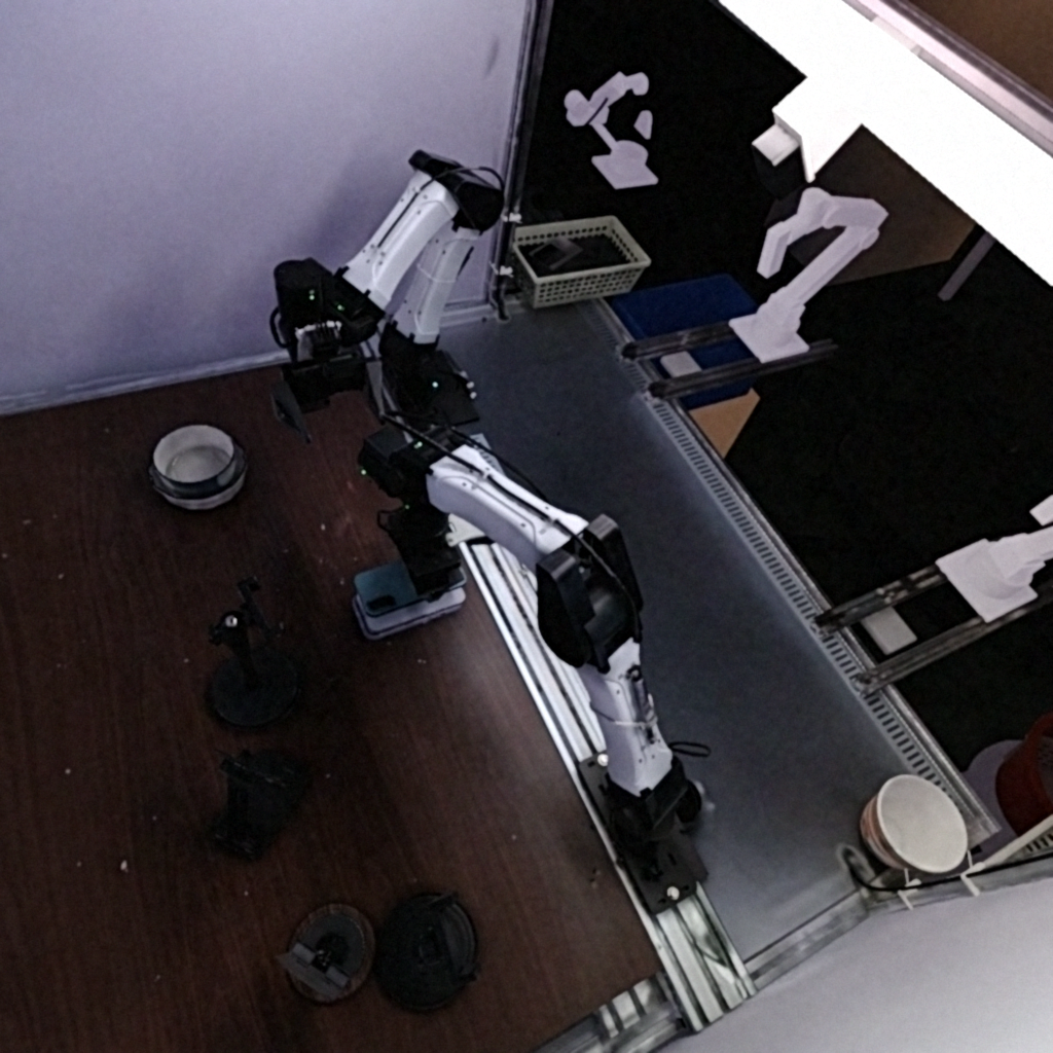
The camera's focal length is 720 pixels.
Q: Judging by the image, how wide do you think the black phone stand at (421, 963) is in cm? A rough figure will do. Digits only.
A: 11
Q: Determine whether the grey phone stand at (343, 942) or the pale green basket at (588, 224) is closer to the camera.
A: grey phone stand
